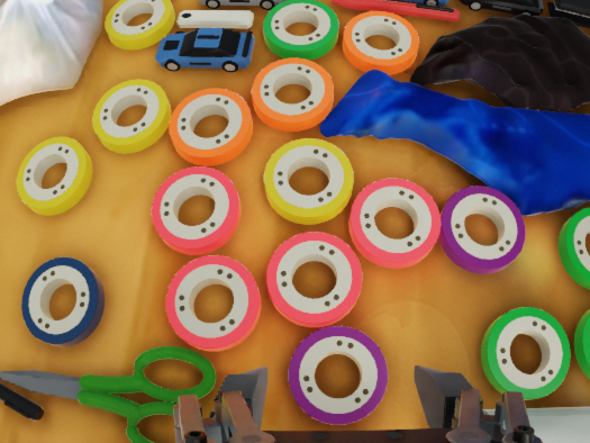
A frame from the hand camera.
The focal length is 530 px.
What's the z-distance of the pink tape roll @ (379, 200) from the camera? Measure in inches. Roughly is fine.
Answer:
12
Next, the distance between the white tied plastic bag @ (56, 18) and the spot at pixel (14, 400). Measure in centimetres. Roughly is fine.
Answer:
25
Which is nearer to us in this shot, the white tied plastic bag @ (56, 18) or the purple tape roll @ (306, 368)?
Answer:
purple tape roll
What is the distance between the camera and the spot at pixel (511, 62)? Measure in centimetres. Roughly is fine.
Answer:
32
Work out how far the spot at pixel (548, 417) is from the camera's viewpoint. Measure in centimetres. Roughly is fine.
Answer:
25
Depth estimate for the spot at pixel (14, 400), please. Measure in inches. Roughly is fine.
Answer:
10
